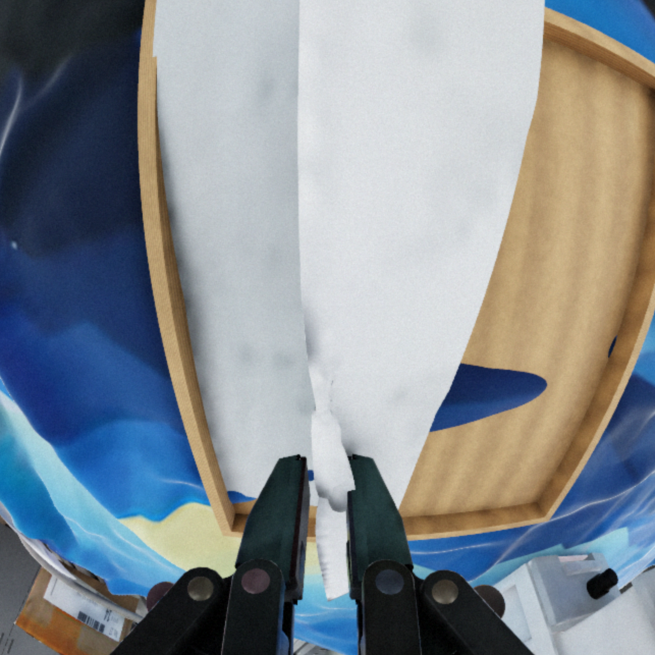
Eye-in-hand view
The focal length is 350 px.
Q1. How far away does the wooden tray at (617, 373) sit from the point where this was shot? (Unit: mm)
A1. Around 159 mm.

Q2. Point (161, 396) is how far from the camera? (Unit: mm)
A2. The camera is 193 mm from point (161, 396).

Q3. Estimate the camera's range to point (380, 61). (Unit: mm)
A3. 45 mm.

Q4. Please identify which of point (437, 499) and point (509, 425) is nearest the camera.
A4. The closer one is point (509, 425).

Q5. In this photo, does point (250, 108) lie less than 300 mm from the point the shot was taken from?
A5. Yes

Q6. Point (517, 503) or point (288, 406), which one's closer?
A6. Pretty sure it's point (288, 406).

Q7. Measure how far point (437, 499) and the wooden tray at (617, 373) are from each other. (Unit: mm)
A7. It's about 150 mm.

